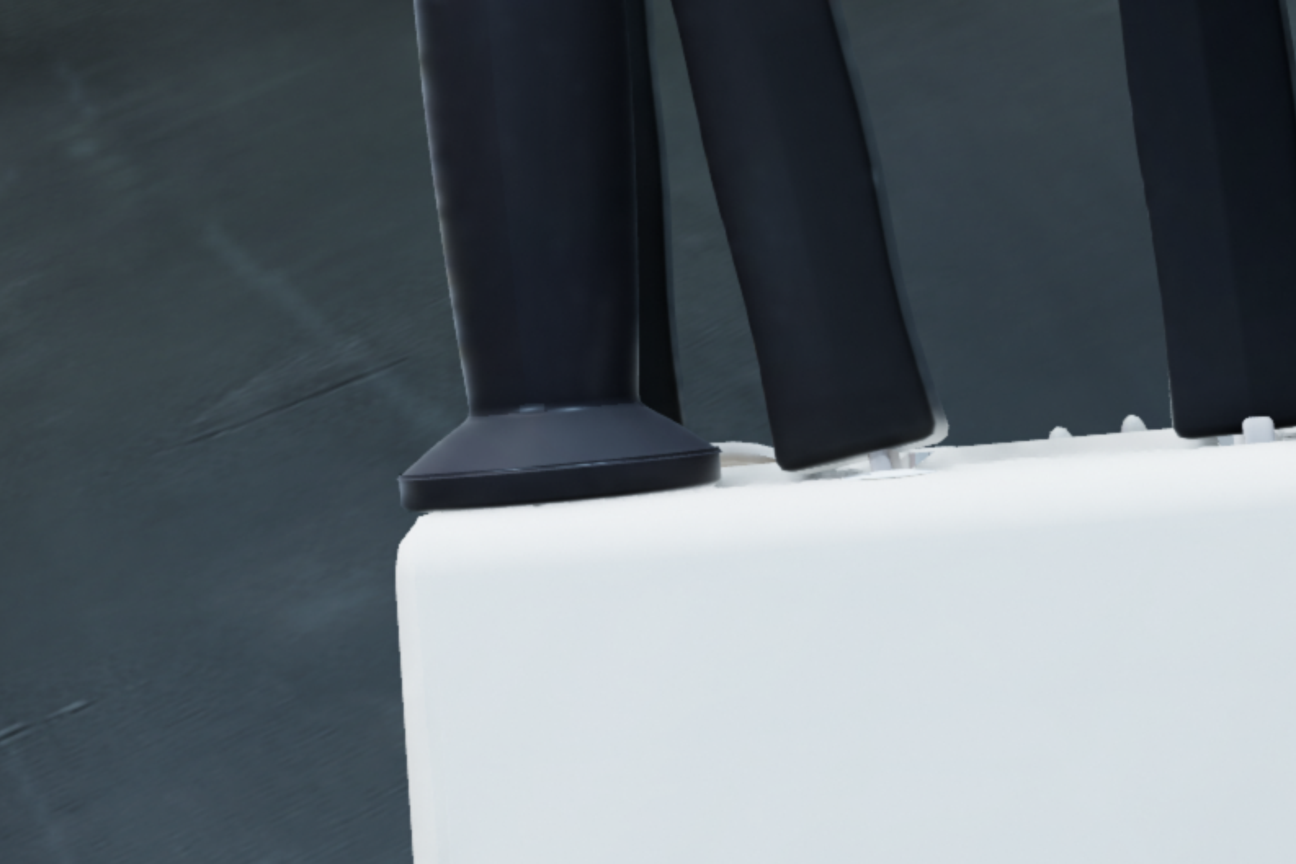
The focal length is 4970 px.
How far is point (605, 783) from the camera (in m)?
0.34
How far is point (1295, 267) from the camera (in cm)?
35.1
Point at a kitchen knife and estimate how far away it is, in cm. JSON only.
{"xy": [817, 361], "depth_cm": 35.4}
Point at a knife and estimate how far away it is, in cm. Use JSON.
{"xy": [1218, 188], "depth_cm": 35.1}
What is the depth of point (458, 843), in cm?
34.4
